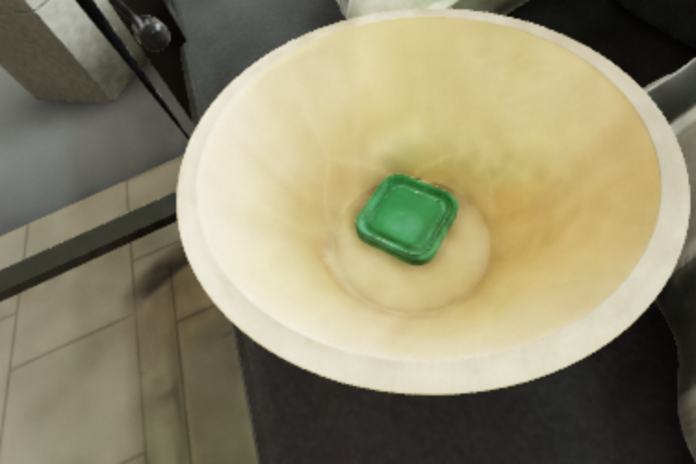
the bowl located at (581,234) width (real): 29.1 centimeters.
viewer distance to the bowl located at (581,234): 26.3 centimeters.
